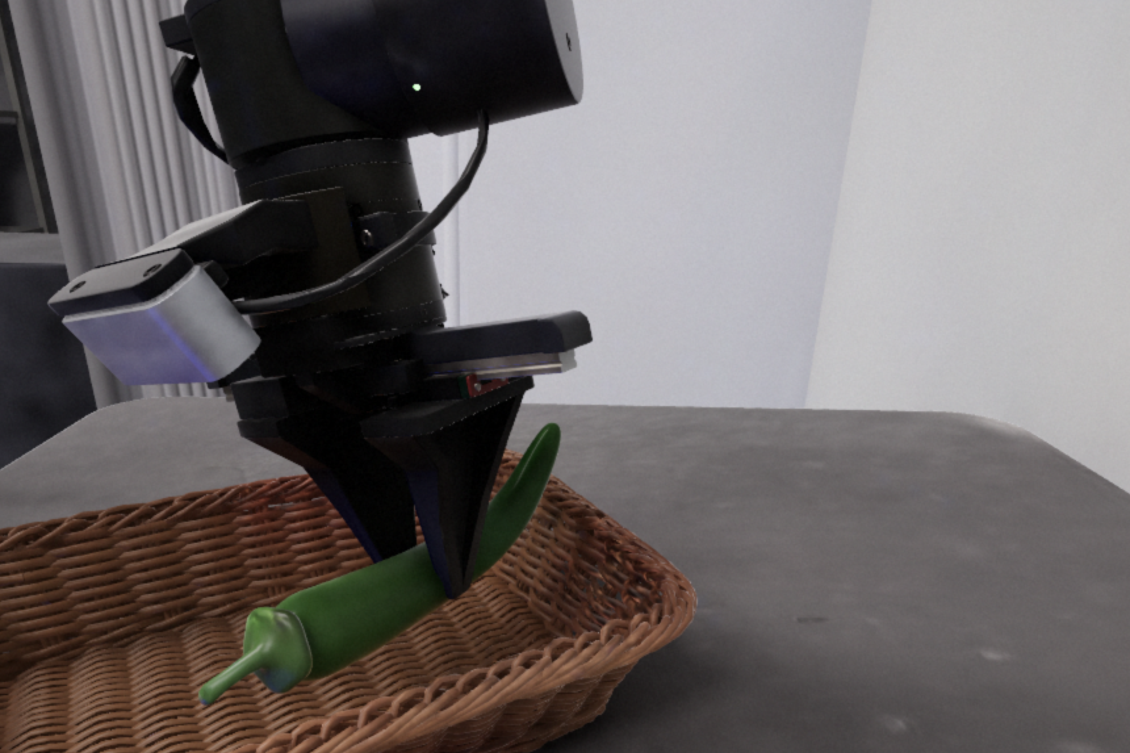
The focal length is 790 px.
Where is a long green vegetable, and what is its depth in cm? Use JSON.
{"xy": [329, 640], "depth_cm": 24.1}
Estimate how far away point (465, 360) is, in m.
0.247
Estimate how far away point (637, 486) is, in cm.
54.6
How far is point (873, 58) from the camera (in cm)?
105.9
